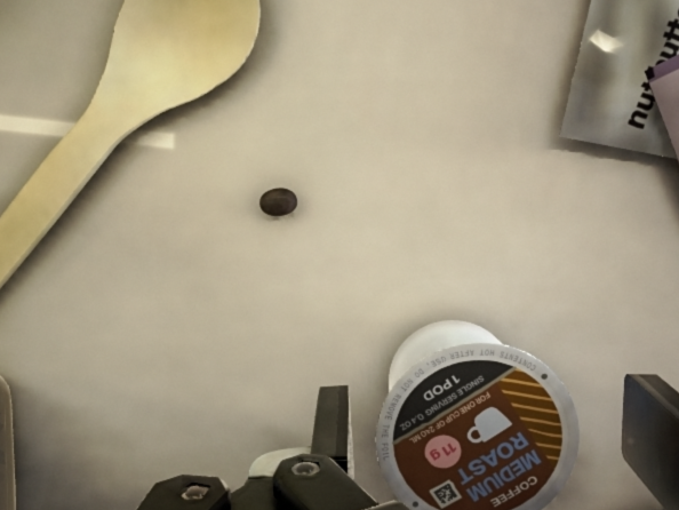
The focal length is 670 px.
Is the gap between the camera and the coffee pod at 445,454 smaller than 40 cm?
yes
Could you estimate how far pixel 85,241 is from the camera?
Roughly 20.5 cm.
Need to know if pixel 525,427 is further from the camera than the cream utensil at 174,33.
no
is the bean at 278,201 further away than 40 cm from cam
no
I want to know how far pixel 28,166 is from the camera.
Its depth is about 20.1 cm.
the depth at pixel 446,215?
Estimated at 20.2 cm.
